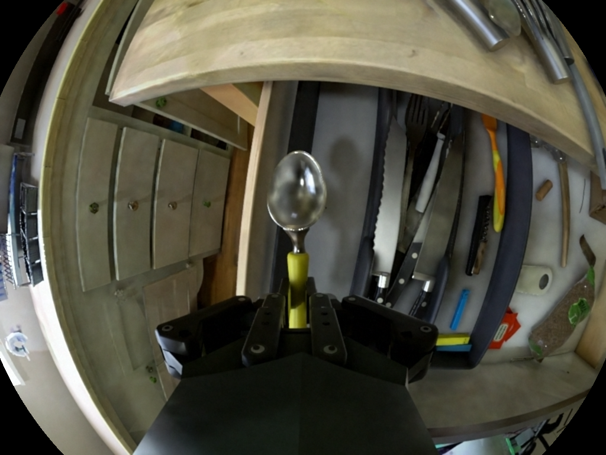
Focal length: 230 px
Which one is closer to the fingertips here, the white bottle opener or the table fork at pixel (x=413, y=137)?
table fork

relative position of the blue bar at pixel (x=463, y=296) wrt fingertips in gripper coords
[mm] Use signs: + is right and up and forward.
(232, -59, 80)

how much to nudge the hand left or right for the knife at pixel (x=382, y=242)
[mm] Use signs: + is right.
100

How far past the fingertips, in the pointing direction, is the knife at pixel (x=382, y=242) (mm)?
95

